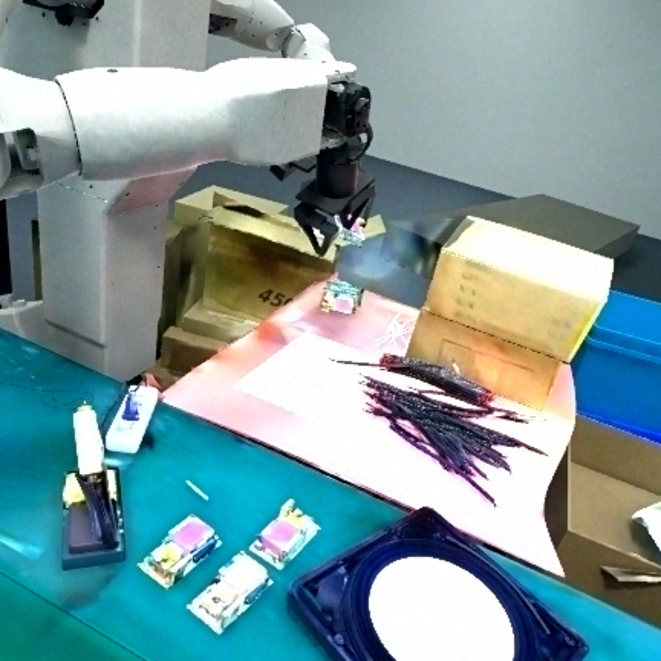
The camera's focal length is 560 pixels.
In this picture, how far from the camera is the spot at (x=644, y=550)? approximately 45.2 inches
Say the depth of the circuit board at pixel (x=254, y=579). approximately 24.4 inches
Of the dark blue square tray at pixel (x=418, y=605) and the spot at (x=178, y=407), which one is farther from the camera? the spot at (x=178, y=407)
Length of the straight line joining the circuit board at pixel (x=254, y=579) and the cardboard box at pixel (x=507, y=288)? approximately 27.1 inches
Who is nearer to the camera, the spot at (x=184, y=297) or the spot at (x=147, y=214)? the spot at (x=147, y=214)
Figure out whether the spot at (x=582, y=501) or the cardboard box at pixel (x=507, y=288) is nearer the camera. the cardboard box at pixel (x=507, y=288)
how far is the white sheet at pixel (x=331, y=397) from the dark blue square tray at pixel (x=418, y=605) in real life approximately 17.6 inches
